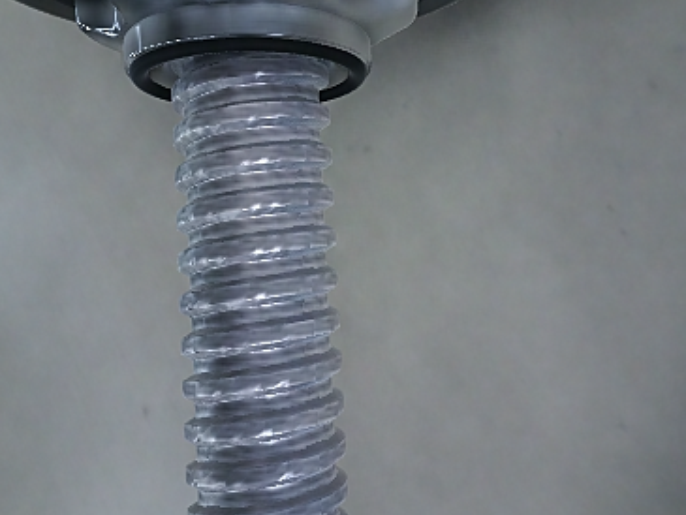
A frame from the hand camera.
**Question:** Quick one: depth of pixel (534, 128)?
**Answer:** approx. 14.7 cm

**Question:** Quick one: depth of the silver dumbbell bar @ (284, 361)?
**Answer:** approx. 11.6 cm

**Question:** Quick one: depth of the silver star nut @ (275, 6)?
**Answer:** approx. 11.0 cm

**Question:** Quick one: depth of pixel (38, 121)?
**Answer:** approx. 25.5 cm

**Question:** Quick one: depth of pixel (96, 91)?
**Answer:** approx. 23.5 cm

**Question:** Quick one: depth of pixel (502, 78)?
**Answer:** approx. 15.1 cm

